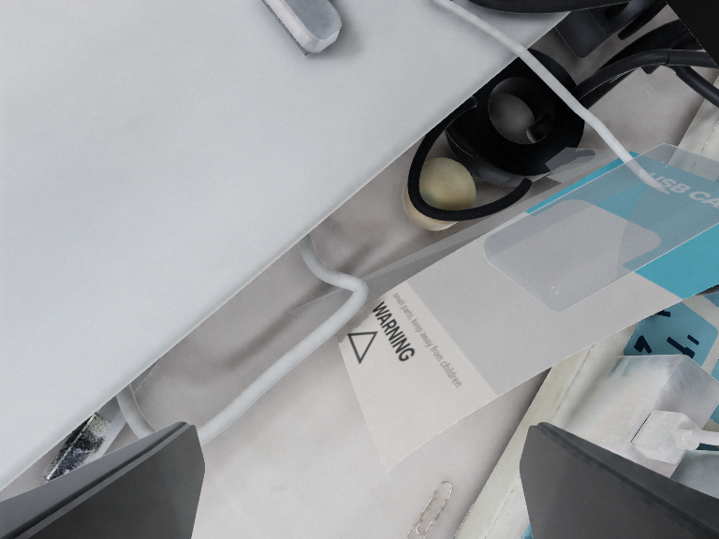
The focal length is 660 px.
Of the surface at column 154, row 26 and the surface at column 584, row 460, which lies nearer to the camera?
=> the surface at column 584, row 460
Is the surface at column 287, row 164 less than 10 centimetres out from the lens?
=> no
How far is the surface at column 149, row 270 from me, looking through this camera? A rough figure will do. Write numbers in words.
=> twenty-two centimetres
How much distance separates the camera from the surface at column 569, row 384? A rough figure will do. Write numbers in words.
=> twenty-eight centimetres
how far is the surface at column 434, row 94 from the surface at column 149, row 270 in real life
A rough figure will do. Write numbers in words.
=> twelve centimetres
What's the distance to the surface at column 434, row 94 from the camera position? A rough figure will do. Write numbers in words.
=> twenty-five centimetres
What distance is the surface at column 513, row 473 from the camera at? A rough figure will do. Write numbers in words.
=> twenty-seven centimetres
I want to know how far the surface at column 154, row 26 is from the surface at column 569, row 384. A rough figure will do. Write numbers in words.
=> twenty-one centimetres
